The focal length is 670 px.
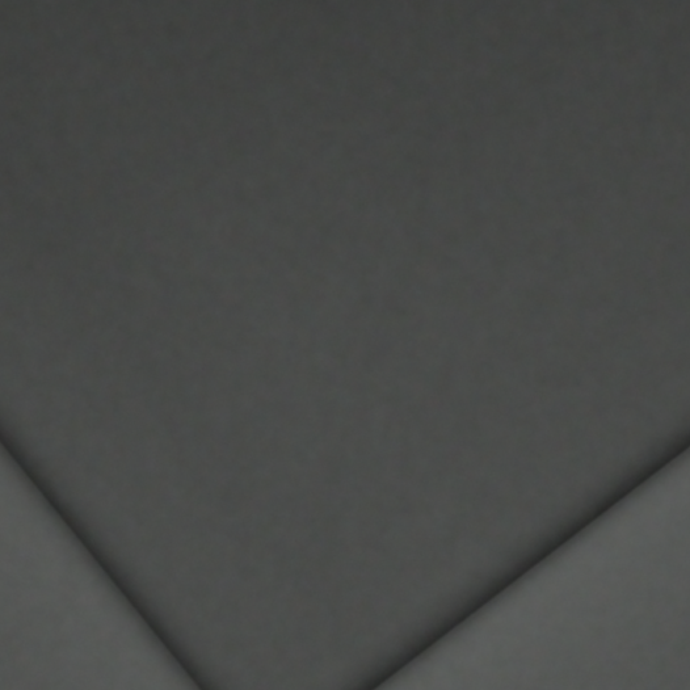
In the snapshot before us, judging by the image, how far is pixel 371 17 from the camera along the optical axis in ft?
0.097

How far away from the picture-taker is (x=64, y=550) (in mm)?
29

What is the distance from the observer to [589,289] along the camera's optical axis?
28mm

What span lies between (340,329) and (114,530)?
1.4cm

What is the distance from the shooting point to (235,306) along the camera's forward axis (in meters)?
0.030

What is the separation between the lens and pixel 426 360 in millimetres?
29

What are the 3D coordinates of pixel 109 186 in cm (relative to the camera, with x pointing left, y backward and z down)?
(1.0, -3.1, -0.7)

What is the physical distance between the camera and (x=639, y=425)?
2.8 centimetres

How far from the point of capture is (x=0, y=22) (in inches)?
1.24

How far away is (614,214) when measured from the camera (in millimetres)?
28

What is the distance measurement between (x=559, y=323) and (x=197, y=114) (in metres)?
0.018

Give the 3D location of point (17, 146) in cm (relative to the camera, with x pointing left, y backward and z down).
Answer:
(1.4, -3.1, -0.9)

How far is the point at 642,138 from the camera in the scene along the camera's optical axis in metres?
0.028

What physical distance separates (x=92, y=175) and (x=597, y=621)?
27 mm

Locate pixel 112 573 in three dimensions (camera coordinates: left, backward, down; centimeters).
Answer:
(1.0, -3.0, 1.0)
